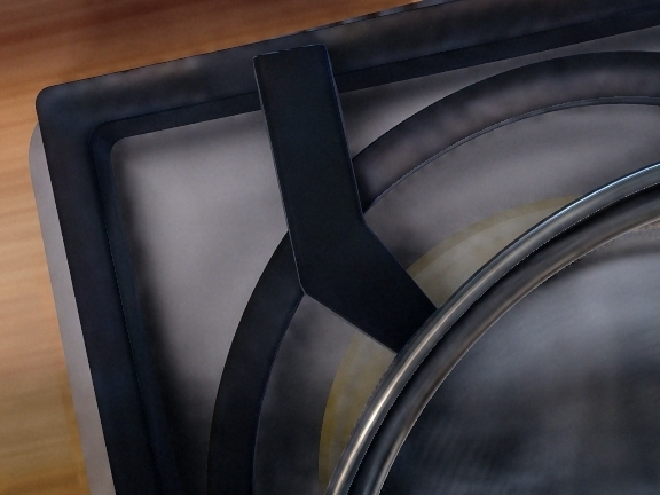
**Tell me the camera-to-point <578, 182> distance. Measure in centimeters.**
13.4

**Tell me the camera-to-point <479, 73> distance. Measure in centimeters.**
13.3

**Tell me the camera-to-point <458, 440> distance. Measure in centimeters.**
10.8

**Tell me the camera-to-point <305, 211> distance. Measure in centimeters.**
11.3

